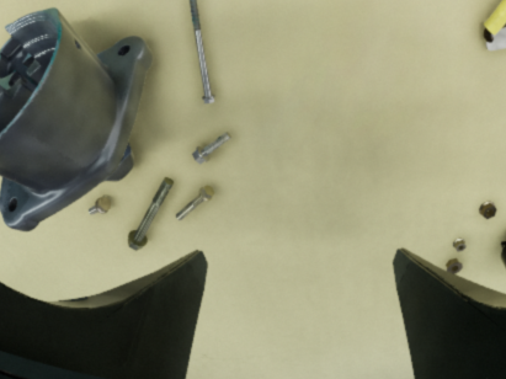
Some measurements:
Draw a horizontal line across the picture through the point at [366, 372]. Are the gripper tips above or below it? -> above
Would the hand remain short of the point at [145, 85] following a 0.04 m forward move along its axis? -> yep
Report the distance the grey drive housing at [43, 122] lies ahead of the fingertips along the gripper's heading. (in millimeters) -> 8
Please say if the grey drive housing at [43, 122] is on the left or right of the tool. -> left
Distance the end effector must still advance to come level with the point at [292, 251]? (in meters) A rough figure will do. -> 0.07
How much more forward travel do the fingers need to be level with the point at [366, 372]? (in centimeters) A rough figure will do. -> 3
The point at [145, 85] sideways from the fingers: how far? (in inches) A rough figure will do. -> left 4
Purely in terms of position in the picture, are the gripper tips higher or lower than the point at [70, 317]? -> higher
